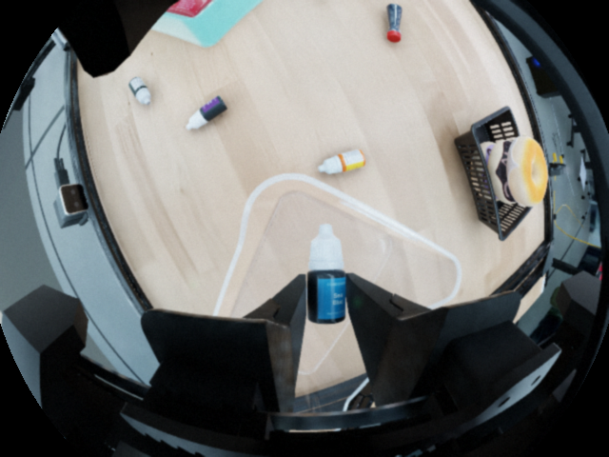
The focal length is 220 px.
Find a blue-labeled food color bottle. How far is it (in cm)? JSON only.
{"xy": [332, 307], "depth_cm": 9.4}
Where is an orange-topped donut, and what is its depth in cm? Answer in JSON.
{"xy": [526, 181], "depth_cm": 14.3}
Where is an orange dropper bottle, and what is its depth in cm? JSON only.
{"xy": [353, 157], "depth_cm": 20.3}
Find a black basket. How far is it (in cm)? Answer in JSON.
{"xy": [485, 212], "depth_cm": 22.2}
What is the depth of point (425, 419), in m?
0.03
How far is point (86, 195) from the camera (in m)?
0.18
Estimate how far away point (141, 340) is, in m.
1.21
